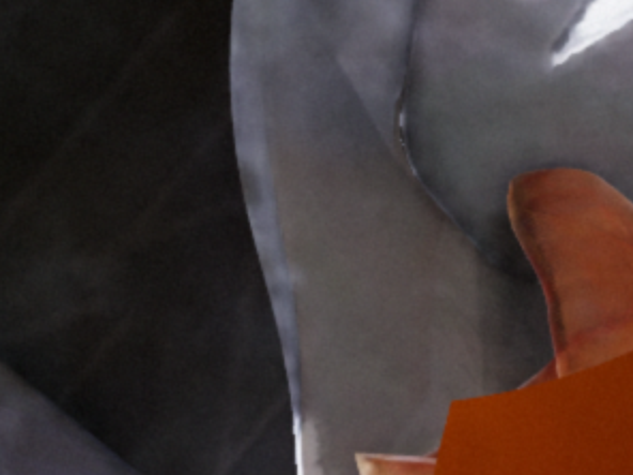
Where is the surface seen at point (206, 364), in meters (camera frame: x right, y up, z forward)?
(-0.107, -0.125, 1.271)

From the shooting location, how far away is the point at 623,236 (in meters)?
0.809

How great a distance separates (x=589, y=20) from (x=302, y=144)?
0.218 m

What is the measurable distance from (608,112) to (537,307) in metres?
0.149

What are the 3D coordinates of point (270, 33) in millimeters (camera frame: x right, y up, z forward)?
(-29, 131, 829)

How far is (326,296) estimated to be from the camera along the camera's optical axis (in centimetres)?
83.5

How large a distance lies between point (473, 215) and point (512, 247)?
0.037m

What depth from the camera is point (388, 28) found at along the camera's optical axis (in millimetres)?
872

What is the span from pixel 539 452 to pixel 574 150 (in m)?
0.907

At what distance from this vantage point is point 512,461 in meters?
0.018

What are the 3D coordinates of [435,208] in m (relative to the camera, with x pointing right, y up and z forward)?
(0.085, 0.021, 0.914)

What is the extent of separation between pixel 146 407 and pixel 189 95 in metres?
0.307

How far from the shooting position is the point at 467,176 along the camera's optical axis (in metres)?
0.905

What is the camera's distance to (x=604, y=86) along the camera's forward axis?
2.941ft

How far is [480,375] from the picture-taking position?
835 mm

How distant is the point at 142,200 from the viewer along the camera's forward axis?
1.242 metres

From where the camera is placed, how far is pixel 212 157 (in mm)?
1240
